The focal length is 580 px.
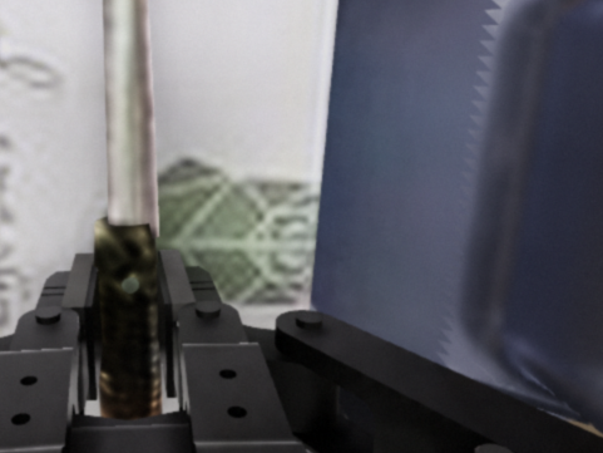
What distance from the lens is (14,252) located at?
15.2 centimetres

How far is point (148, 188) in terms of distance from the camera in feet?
0.433

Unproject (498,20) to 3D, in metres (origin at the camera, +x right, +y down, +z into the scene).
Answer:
(0.094, -0.110, 0.345)

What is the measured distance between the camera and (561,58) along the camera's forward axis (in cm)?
32.1

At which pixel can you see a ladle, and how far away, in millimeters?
(127,149), 126 millimeters

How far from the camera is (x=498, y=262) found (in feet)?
1.208

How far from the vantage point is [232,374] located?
0.087m

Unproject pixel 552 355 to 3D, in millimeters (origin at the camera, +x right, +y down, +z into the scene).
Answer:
(108, 60, 335)

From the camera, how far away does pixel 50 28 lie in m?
0.138

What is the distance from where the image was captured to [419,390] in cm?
9.7

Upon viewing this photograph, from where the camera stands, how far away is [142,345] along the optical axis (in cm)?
14.6
